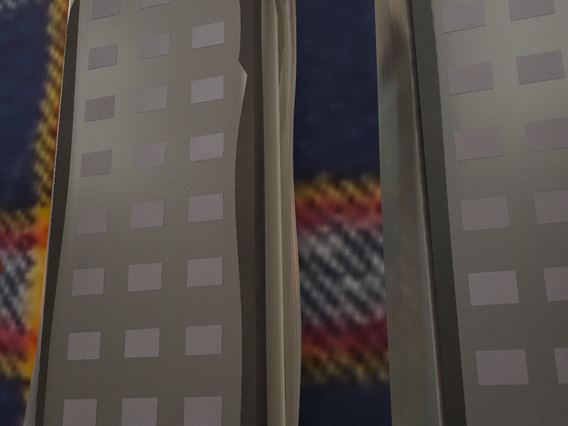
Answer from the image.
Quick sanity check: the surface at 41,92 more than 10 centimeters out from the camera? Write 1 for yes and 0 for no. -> 1
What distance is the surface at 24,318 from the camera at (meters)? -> 0.153 meters.
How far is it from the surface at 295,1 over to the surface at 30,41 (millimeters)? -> 77 millimeters.
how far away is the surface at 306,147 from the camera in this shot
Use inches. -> 5.6 inches.
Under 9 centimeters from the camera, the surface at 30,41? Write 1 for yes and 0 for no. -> 0
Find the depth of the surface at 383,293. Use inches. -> 5.0 inches.
